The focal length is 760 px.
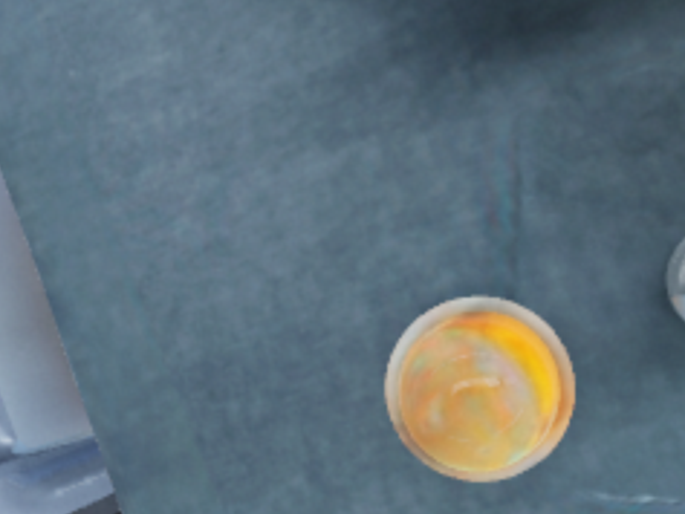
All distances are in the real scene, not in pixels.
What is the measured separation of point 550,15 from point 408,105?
0.247 ft

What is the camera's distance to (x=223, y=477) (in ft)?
1.278

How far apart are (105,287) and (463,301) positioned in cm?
19.2

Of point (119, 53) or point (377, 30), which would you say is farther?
point (119, 53)

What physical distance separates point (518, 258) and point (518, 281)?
1.1 centimetres

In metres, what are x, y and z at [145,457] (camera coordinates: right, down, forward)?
(-0.107, 0.110, 0.400)

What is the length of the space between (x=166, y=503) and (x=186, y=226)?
15.0 centimetres

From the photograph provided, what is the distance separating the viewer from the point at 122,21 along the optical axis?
41.7cm

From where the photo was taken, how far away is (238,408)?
390 millimetres

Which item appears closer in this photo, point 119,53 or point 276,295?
point 276,295

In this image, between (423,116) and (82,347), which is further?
(82,347)

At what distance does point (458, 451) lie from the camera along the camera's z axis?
317 mm

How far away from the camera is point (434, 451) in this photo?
0.325 meters

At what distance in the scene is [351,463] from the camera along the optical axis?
1.231 feet

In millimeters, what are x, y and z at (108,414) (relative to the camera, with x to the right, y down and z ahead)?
(-128, 87, 406)

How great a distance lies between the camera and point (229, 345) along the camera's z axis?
39.3cm

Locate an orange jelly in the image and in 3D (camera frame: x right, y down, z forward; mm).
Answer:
[463,376], at (51, 51, 314)

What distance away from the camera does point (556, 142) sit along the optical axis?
0.365 meters
